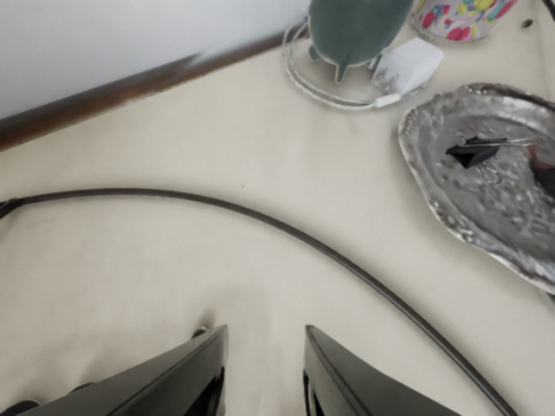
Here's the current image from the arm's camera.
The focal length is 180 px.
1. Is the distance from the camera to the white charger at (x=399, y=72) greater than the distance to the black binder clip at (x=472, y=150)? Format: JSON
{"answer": true}
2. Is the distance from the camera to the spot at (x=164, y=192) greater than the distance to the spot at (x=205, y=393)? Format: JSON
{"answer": true}
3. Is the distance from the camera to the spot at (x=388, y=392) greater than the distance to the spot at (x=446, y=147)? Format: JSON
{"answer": false}
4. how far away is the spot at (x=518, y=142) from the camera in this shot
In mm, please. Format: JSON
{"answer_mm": 156}
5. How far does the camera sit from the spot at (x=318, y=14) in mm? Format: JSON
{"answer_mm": 152}
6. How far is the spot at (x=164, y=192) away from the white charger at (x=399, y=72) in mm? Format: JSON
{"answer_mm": 239}
